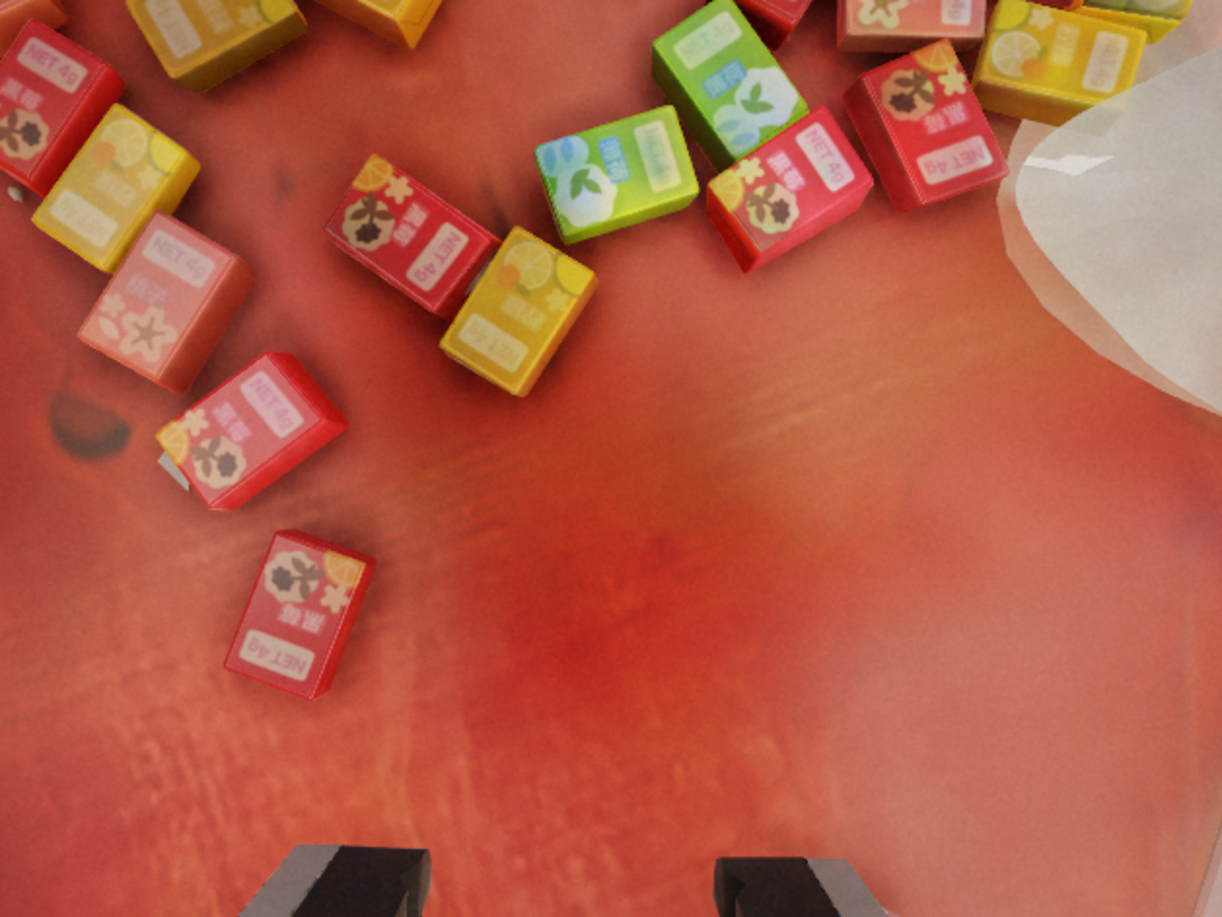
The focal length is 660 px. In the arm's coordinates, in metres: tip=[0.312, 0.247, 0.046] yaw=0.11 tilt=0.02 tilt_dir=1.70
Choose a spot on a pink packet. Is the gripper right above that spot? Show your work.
Pink packet: pixel (174, 291)
Where the gripper would land: (575, 773)
Offset right in the picture ≈ -0.070 m
Offset up in the picture ≈ 0.082 m
Picture right, in the arm's axes = (cos(yaw), sin(yaw)) = (cos(0.11), sin(0.11)) = (0.994, 0.110)
Picture up, in the arm's axes = (-sin(yaw), cos(yaw)) = (-0.110, 0.994)
Move = offset right · picture right + offset up · picture up = -0.070 · (0.994, 0.110) + 0.082 · (-0.110, 0.994) = (-0.079, 0.074) m
Target = tip + move = (0.312, 0.247) + (-0.079, 0.074) = (0.233, 0.321) m
Distance to move = √((-0.079)² + 0.074²) = 0.108 m
Lined up (within 0.02 m)? 0.108 ≥ 0.02, so no
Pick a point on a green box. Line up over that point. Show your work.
Green box: pixel (643, 166)
Where the gripper would land: (575, 773)
Offset right in the picture ≈ 0.008 m
Offset up in the picture ≈ 0.107 m
Picture right, in the arm's axes = (cos(yaw), sin(yaw)) = (cos(0.11), sin(0.11)) = (0.994, 0.110)
Picture up, in the arm's axes = (-sin(yaw), cos(yaw)) = (-0.110, 0.994)
Move = offset right · picture right + offset up · picture up = 0.008 · (0.994, 0.110) + 0.107 · (-0.110, 0.994) = (-0.004, 0.107) m
Target = tip + move = (0.312, 0.247) + (-0.004, 0.107) = (0.308, 0.354) m
Distance to move = √((-0.004)² + 0.107²) = 0.107 m
Lined up already (within 0.02 m)? 0.107 ≥ 0.02, so no
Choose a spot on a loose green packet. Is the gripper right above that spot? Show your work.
Loose green packet: pixel (728, 117)
Where the gripper would land: (575, 773)
Offset right in the picture ≈ 0.023 m
Offset up in the picture ≈ 0.116 m
Picture right, in the arm's axes = (cos(yaw), sin(yaw)) = (cos(0.11), sin(0.11)) = (0.994, 0.110)
Picture up, in the arm's axes = (-sin(yaw), cos(yaw)) = (-0.110, 0.994)
Move = offset right · picture right + offset up · picture up = 0.023 · (0.994, 0.110) + 0.116 · (-0.110, 0.994) = (0.010, 0.118) m
Target = tip + move = (0.312, 0.247) + (0.010, 0.118) = (0.322, 0.365) m
Distance to move = √(0.010² + 0.118²) = 0.118 m
Lined up (within 0.02 m)? 0.118 ≥ 0.02, so no
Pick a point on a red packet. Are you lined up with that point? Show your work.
Red packet: pixel (294, 411)
Where the gripper would land: (575, 773)
Offset right in the picture ≈ -0.050 m
Offset up in the picture ≈ 0.062 m
Picture right, in the arm's axes = (cos(yaw), sin(yaw)) = (cos(0.11), sin(0.11)) = (0.994, 0.110)
Picture up, in the arm's axes = (-sin(yaw), cos(yaw)) = (-0.110, 0.994)
Move = offset right · picture right + offset up · picture up = -0.050 · (0.994, 0.110) + 0.062 · (-0.110, 0.994) = (-0.057, 0.056) m
Target = tip + move = (0.312, 0.247) + (-0.057, 0.056) = (0.255, 0.303) m
Distance to move = √((-0.057)² + 0.056²) = 0.080 m
Lined up (within 0.02 m)? 0.080 ≥ 0.02, so no
